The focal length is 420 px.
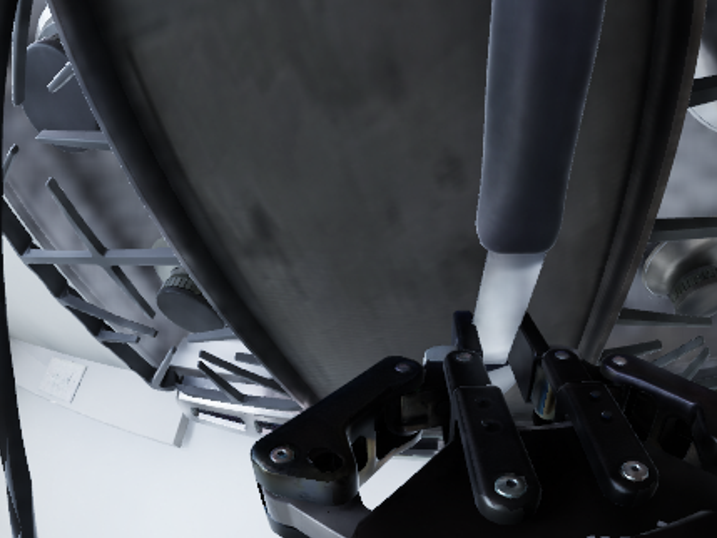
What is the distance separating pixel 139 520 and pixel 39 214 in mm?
427

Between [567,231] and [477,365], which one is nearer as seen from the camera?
[477,365]

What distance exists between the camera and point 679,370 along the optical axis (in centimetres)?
34.7

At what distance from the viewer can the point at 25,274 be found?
45.9cm

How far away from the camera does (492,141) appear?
0.096m

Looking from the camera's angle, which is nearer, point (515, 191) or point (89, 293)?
point (515, 191)

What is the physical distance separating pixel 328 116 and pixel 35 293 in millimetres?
600

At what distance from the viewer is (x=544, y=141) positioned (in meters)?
0.091

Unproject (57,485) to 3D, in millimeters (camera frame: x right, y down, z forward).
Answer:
(-519, 376, 516)

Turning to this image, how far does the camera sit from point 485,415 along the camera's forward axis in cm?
8.7

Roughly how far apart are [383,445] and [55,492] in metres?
0.736

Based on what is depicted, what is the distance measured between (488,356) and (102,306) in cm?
43.6

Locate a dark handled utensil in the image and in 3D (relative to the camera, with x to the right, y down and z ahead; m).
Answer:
(539, 15), at (0.037, -0.053, 0.070)

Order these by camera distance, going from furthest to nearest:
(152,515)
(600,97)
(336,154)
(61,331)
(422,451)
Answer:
(61,331) → (152,515) → (422,451) → (336,154) → (600,97)

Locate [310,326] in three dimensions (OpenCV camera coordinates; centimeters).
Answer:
(-3.1, 3.6, 25.7)

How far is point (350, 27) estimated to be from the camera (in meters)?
0.116

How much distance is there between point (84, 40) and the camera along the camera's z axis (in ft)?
0.398

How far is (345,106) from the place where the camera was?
0.138 metres
